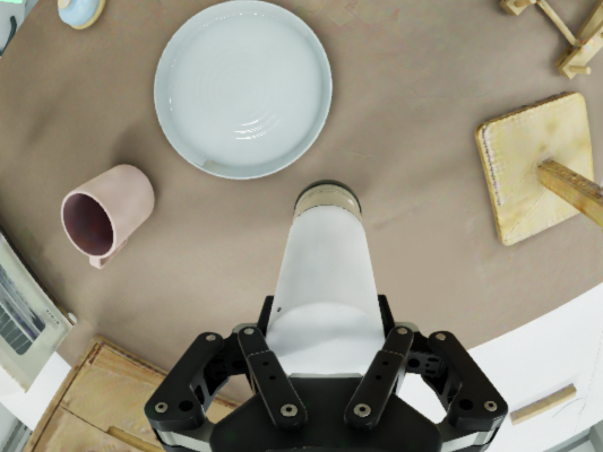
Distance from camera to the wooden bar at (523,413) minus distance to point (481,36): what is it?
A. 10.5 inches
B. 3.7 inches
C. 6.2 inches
A.
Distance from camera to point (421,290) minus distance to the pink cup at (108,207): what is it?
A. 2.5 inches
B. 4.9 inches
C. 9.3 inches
B.
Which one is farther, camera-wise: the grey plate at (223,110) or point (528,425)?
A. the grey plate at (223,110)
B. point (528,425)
B.
